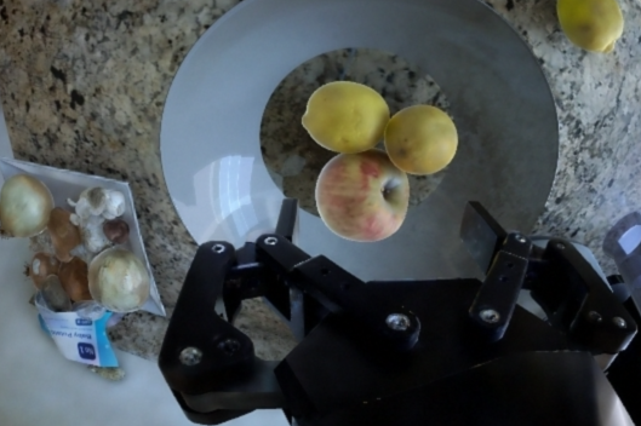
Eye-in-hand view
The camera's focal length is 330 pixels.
Measured against the claw, pixel (101, 65) lies left.
For the TCP to aim directly at the yellow lemon at (589, 30), the required in-plane correction is 17.8 centimeters right and 12.4 centimeters up.
Counting only the direction the gripper points, pixel (326, 201) is ahead of the jaw tips by 7.6 centimeters.
The sideways and vertical offset from the gripper's axis to the yellow onion at (22, 205) is 41.2 centimeters left and 5.6 centimeters down.
To center on pixel (326, 201), the arm must translate left.
In the wrist camera frame, the gripper points at pixel (101, 65) by going up.
